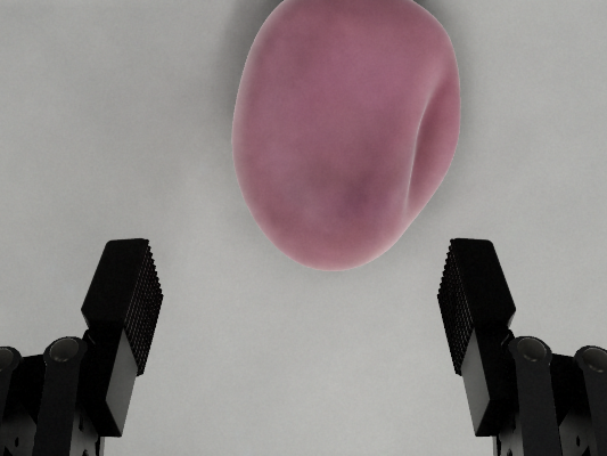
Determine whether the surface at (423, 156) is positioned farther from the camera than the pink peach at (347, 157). yes
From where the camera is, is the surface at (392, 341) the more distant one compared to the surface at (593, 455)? yes
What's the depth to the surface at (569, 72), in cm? 16.8
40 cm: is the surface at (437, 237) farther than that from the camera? no
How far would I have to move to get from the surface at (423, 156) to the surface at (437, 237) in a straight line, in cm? 4.2
